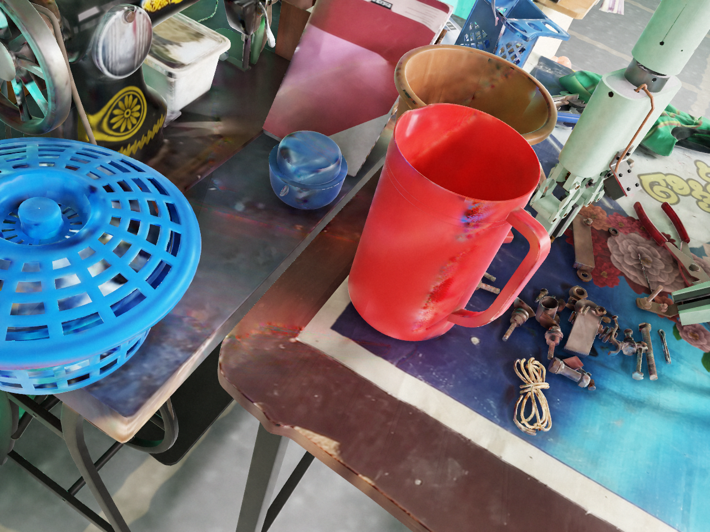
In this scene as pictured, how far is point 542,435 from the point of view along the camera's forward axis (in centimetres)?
54.8

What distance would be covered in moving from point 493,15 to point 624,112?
38.5 cm

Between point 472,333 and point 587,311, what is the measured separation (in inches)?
5.12

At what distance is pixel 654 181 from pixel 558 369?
43.0 cm

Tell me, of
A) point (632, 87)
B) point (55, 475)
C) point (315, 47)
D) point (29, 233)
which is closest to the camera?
point (29, 233)

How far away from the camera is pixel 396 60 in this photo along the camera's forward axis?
0.768 meters

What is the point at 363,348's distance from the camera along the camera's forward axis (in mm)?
568

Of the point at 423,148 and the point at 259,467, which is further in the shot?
the point at 259,467

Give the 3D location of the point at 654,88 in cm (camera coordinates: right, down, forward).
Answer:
(27.2, -16.1, 55.3)

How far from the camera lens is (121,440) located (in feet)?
1.628

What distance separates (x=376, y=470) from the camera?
1.616 feet

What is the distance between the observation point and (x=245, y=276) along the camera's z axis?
605mm

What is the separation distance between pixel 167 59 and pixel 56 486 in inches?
31.10

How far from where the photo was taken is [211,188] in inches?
26.64

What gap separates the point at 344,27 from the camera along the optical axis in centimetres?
77.9

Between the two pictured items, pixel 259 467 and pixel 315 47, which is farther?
pixel 315 47

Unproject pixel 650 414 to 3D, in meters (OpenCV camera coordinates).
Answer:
(0.287, 0.144, 0.591)
